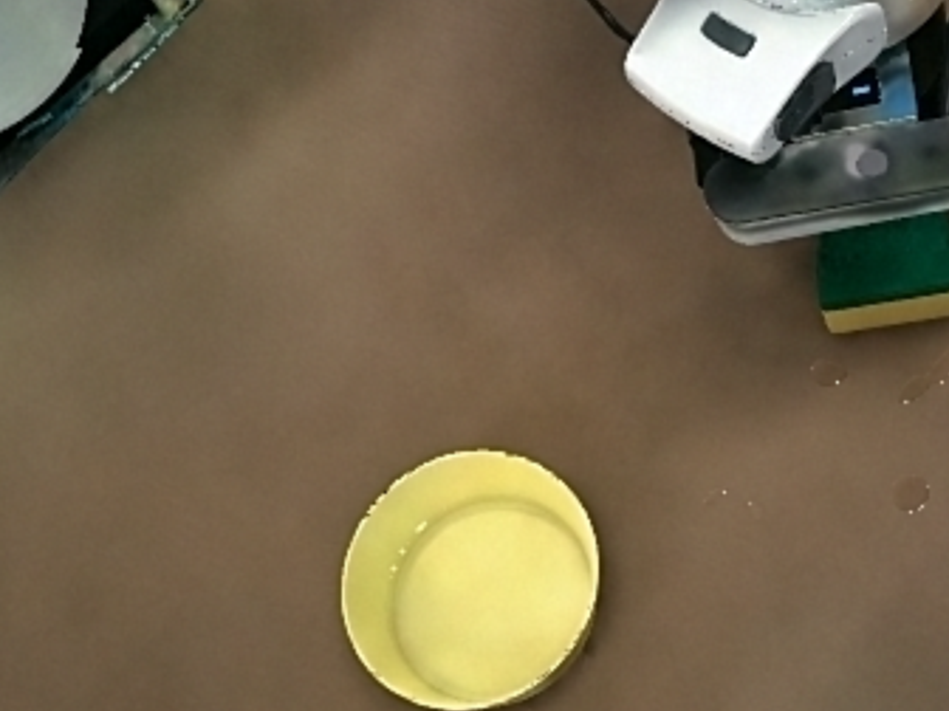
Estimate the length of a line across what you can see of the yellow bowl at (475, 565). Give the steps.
True size ≈ 11.7 cm
Opposite edges: (342, 581), (598, 581)
Size in pixels = 598 − 342 = 256 px
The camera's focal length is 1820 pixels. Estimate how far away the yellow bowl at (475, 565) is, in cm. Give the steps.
Depth = focal length × true size / size in pixels = 1820 × 11.7 / 256 = 83.2 cm
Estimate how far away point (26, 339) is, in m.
0.981
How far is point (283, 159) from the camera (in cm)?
98.8
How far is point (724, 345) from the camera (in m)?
0.880
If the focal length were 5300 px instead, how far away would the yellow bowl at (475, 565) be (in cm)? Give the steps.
Depth = focal length × true size / size in pixels = 5300 × 11.7 / 256 = 242.2 cm
